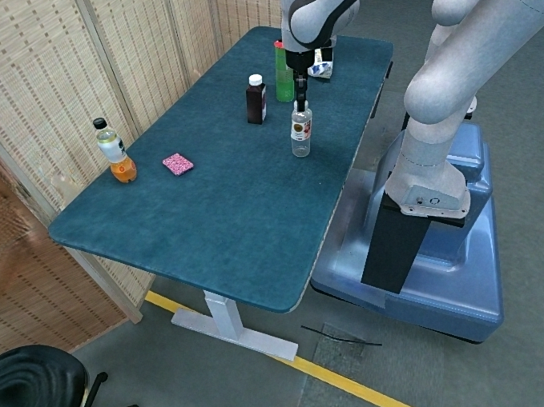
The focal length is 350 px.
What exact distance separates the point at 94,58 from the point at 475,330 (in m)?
1.574

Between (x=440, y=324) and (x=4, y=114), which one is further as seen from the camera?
(x=440, y=324)

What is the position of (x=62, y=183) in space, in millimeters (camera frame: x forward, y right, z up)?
(1049, -616, 58)

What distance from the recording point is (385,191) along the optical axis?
97.3cm

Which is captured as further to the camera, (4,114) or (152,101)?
(152,101)

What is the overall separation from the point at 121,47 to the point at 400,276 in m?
1.232

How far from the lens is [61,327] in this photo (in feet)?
4.351

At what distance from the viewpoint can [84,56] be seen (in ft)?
3.513

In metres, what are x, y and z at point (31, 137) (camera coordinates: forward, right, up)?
(0.931, -0.624, 0.173)

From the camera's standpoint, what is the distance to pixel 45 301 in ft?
3.958

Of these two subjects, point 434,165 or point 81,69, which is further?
point 81,69

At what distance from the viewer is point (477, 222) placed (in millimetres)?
1433

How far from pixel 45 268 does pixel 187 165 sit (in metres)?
0.558

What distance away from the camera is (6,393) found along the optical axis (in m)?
0.978

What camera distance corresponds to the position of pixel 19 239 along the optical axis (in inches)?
39.91

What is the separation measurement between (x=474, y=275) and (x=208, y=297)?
97.2 cm

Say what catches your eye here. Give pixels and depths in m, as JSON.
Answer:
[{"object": "dark purple grape juice bottle", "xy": [255, 105], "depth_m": 1.183}, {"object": "clear bottle", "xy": [299, 120], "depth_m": 1.003}, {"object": "orange drink bottle", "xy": [116, 156], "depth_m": 0.997}]

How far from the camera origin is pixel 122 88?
1.251 metres
